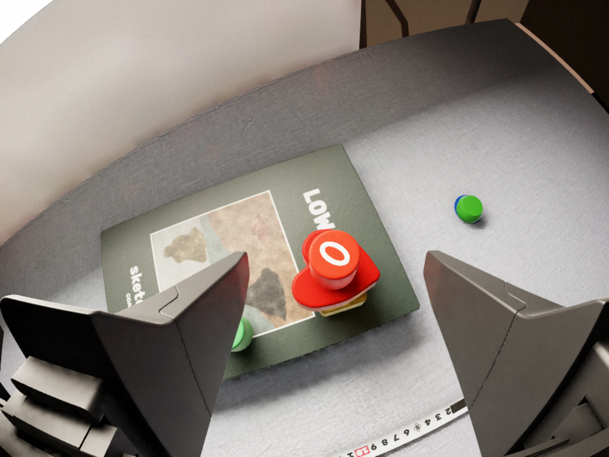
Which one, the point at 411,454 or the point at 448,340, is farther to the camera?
the point at 411,454

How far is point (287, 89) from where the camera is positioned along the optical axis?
1.178 feet

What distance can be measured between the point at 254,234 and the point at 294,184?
0.183 feet

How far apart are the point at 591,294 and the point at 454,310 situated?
31.7 centimetres

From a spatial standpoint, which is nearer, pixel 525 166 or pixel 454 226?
pixel 454 226

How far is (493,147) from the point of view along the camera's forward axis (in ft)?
1.026

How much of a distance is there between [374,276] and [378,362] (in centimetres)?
9.5

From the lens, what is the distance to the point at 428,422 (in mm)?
210

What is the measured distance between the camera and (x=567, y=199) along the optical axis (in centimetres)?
28.2

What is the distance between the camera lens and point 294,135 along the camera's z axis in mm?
329

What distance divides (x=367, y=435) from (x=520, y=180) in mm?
307

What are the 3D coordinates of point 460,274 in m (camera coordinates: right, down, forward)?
(0.045, 0.013, 0.081)

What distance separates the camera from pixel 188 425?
6.1 centimetres

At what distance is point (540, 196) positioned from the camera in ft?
0.937

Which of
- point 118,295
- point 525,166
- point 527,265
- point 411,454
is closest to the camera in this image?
point 411,454

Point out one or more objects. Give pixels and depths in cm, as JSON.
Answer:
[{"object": "green toy", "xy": [470, 209], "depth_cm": 26.7}, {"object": "red cylinder", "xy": [327, 247], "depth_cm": 16.8}, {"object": "tape measure", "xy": [429, 423], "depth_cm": 21.0}]

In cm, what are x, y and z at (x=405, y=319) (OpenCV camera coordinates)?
(8.6, 7.8, 24.9)

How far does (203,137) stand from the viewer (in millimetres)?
337
